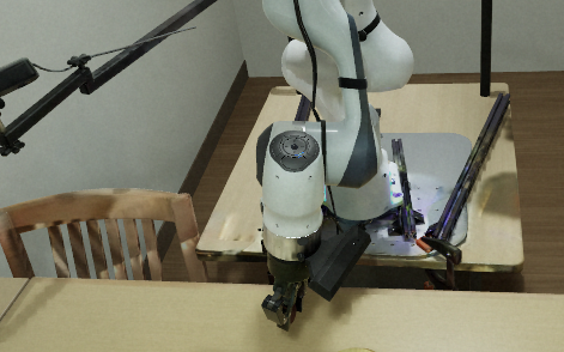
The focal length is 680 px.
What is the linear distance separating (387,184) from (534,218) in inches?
54.30

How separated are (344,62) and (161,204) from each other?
699mm

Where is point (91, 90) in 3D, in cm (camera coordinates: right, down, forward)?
(-35.2, -15.9, 127.3)

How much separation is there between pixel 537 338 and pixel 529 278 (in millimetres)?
1227

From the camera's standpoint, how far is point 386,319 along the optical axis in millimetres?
1261

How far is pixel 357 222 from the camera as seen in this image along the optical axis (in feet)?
4.867

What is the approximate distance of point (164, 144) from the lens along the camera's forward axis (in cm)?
275.7

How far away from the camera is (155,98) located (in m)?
2.672

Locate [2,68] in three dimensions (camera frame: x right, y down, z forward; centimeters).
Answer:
(-41.6, -16.1, 103.1)

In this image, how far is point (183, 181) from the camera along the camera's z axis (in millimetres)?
2945

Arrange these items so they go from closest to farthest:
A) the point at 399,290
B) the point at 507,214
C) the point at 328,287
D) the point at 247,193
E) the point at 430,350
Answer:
the point at 328,287 < the point at 430,350 < the point at 399,290 < the point at 507,214 < the point at 247,193

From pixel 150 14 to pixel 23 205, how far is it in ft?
4.161

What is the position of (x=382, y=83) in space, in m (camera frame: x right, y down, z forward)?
(0.187, -0.173, 1.250)

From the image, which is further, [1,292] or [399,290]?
[1,292]

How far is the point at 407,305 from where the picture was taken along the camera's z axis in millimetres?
1279

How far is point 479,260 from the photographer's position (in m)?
1.346

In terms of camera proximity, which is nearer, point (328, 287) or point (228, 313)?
point (328, 287)

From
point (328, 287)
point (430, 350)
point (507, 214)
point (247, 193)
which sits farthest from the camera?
point (247, 193)

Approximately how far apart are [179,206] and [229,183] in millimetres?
213

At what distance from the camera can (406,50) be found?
1.241m

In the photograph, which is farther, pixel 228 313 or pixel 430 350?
pixel 228 313

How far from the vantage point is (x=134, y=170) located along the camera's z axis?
2.488m

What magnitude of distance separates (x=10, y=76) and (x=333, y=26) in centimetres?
48.9
